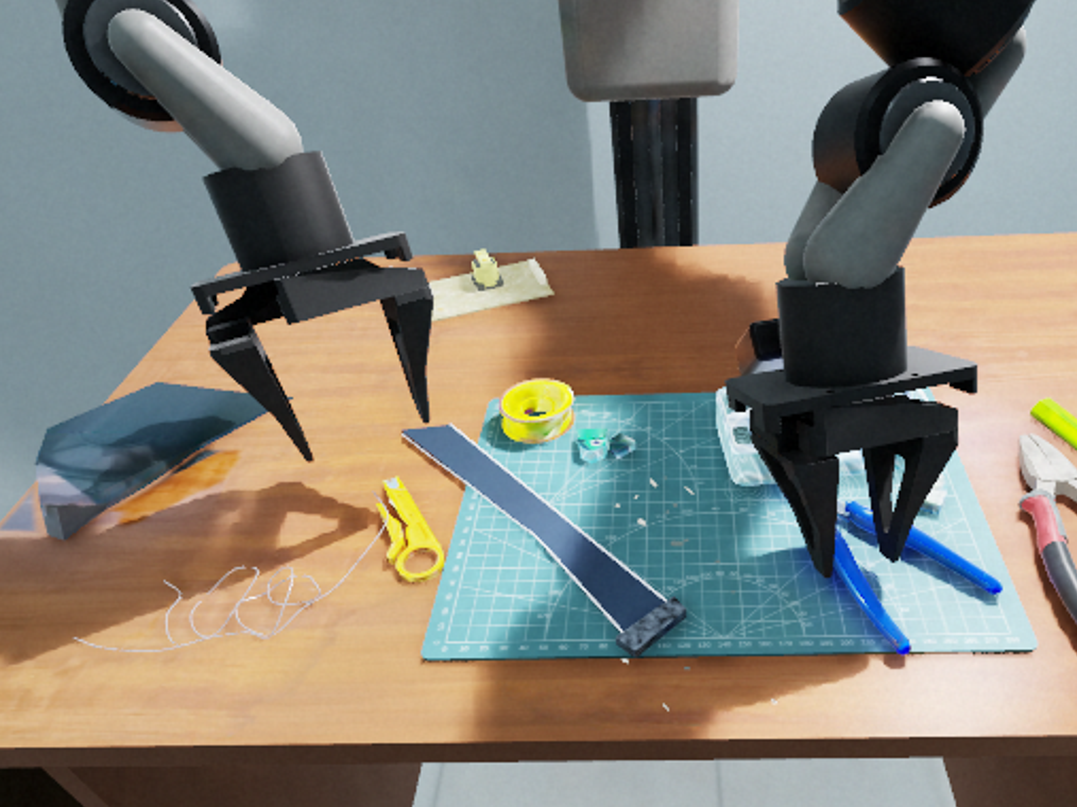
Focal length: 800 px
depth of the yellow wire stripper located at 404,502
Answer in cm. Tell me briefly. 48.3 centimetres, roughly.
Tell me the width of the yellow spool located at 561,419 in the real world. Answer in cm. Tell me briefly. Close to 4.5 centimetres.
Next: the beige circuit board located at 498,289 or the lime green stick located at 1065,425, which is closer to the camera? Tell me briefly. The nearer one is the lime green stick.
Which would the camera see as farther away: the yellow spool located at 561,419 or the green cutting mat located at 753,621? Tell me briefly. The yellow spool.
